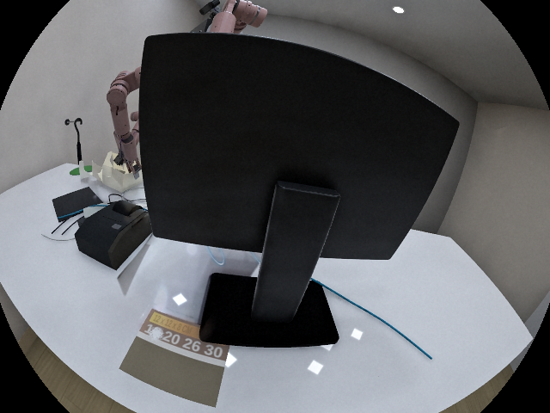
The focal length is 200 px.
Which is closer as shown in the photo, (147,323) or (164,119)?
(164,119)

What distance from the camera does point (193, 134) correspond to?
0.576 ft

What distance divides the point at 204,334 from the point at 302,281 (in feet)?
0.554

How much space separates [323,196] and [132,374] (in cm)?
34.2

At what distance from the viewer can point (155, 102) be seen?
153 millimetres

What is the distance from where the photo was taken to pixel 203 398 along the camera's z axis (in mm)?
160

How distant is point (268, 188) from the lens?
21.3 cm

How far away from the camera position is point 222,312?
11.33 inches

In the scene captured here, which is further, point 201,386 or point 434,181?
point 434,181

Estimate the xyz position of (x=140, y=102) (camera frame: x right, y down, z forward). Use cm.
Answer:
(-13.4, -10.3, 15.0)

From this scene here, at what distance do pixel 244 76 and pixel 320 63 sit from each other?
0.228ft

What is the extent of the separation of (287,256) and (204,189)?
12.1cm

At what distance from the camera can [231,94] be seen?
0.158m

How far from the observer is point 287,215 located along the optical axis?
0.672 feet

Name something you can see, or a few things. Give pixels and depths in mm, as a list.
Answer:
- black receipt printer (124, 233): 328 mm
- black monitor (324, 188): 214 mm

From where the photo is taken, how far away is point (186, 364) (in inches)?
7.86

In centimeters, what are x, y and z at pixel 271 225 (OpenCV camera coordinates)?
(-0.4, 2.1, 21.2)

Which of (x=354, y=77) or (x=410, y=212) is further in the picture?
(x=410, y=212)
